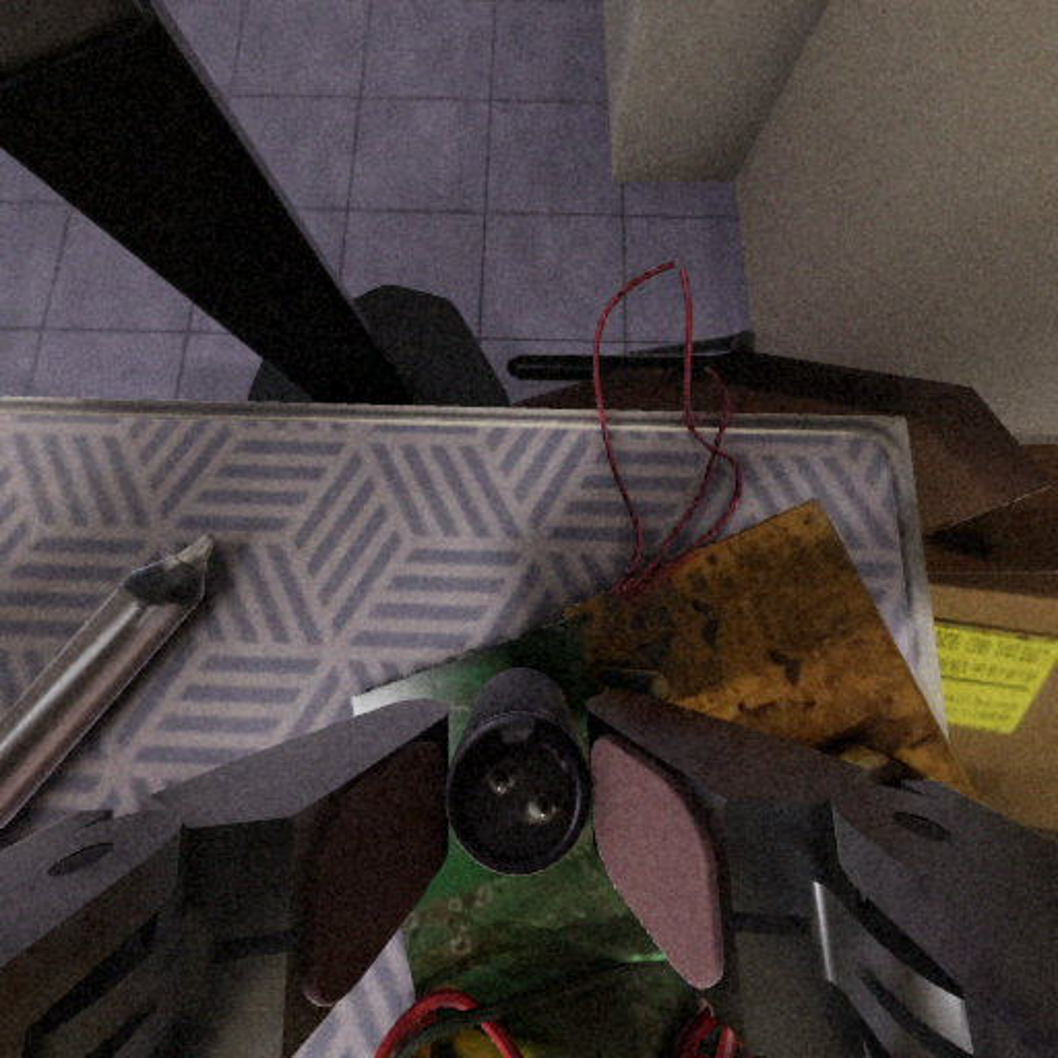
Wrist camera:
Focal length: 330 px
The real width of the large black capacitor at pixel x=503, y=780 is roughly 1.3 inches.
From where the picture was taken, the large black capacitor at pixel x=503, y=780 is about 2.9 inches away.
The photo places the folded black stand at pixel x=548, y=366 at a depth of 16.3 inches.
